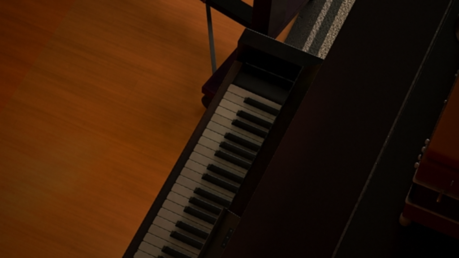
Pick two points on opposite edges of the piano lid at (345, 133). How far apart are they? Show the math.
Actual size ≈ 17.0 cm
Opposite edges: (298, 109), (380, 152)
Size in the image = √((380 − 298)² + (152 − 109)²) = 93 px
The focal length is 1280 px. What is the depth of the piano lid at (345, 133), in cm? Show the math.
Depth = focal length × actual size ÷ size in the image = 1280 × 17.0 ÷ 93 = 234.0 cm
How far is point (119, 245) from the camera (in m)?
3.634
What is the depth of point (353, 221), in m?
2.231
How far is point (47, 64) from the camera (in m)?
3.955
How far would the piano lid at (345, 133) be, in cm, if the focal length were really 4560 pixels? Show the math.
Depth = focal length × actual size ÷ size in the image = 4560 × 17.0 ÷ 93 = 833.5 cm
